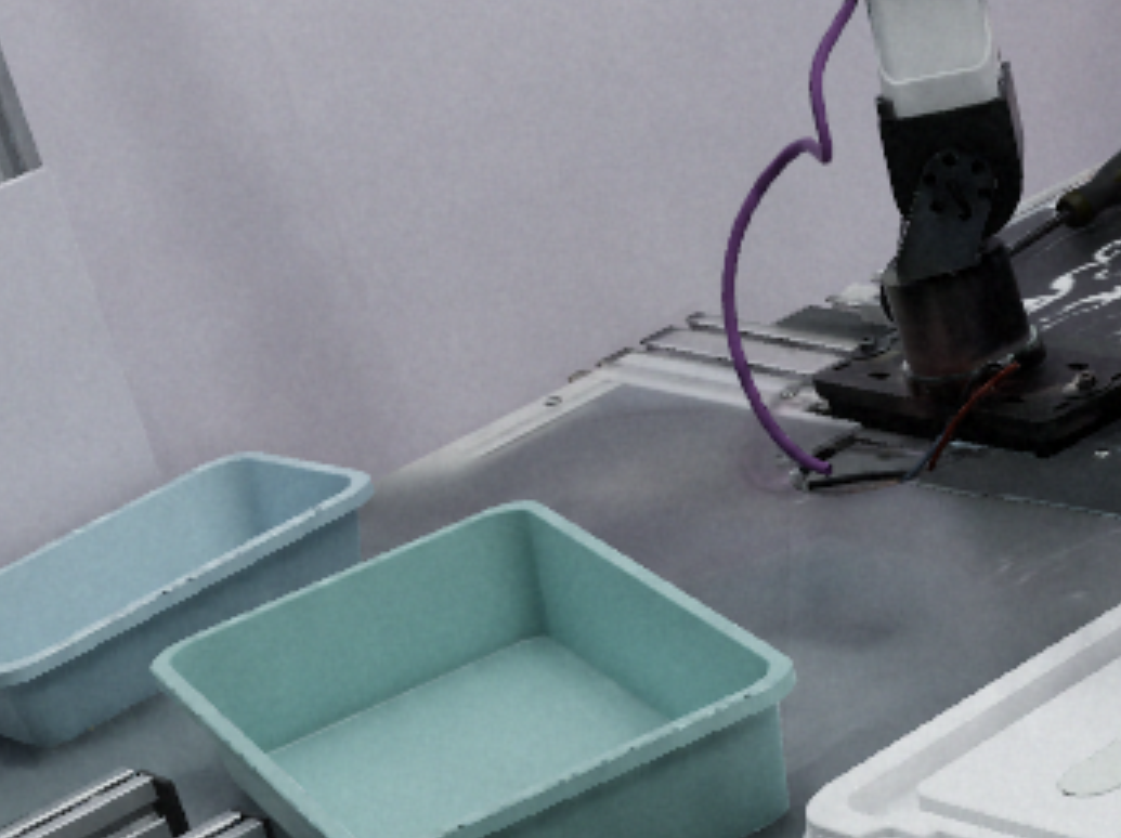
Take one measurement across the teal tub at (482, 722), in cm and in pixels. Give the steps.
Real size ≈ 20.4 cm
Edges: (279, 824), (723, 617)
Size in pixels = sqrt((723 - 279)^2 + (824 - 617)^2) = 490 px
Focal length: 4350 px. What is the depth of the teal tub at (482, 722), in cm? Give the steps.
Depth = focal length * real size / size in pixels = 4350 * 20.4 / 490 = 181.1 cm
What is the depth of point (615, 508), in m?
2.122
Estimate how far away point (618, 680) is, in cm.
189.0
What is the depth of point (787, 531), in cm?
202.4
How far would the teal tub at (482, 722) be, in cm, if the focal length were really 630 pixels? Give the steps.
Depth = focal length * real size / size in pixels = 630 * 20.4 / 490 = 26.2 cm
